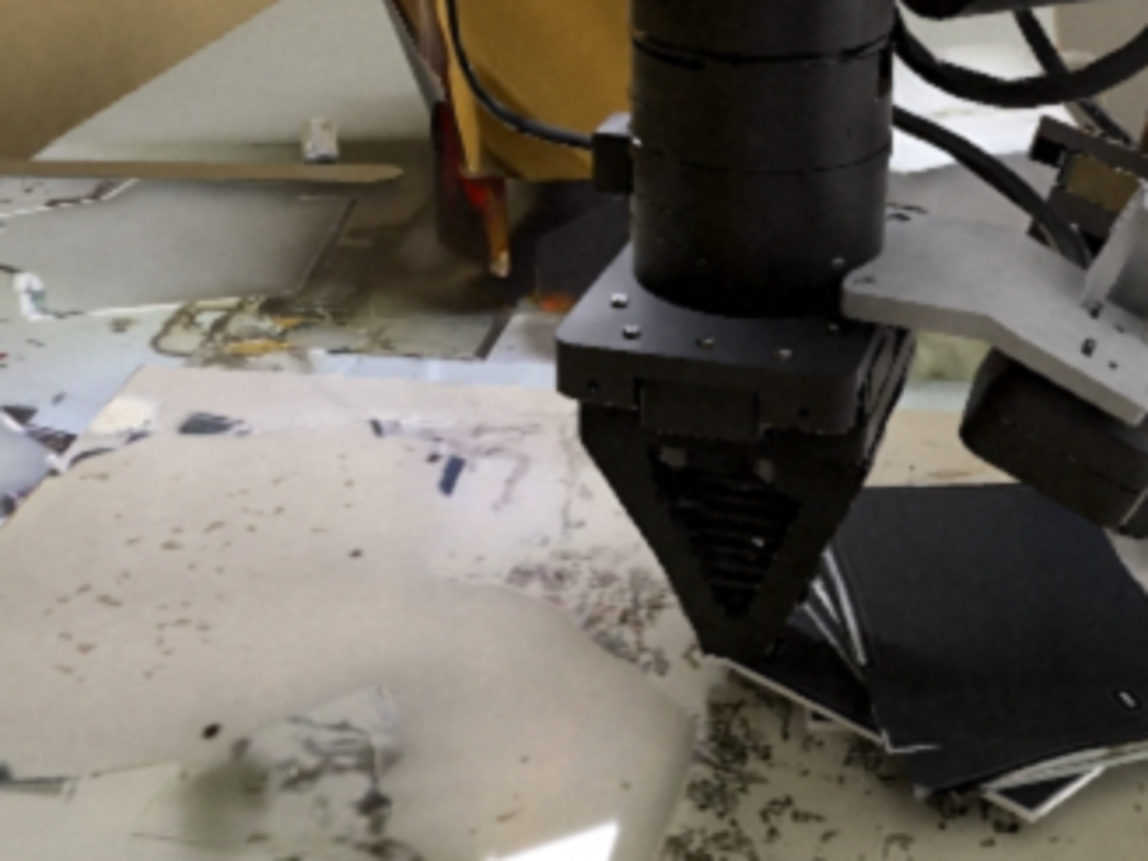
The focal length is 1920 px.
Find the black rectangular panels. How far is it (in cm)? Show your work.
Position in the image: (1079, 642)
Edges: (847, 627), (1136, 587)
Size in the image = √((1136 − 847)² + (627 − 587)²) = 292 px
Actual size ≈ 7.8 cm
Distance from the camera = focal length × actual size / size in the image = 1920 × 7.8 / 292 = 51.3 cm
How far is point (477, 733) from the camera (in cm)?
45.0
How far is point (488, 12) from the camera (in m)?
0.624
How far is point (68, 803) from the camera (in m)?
0.421
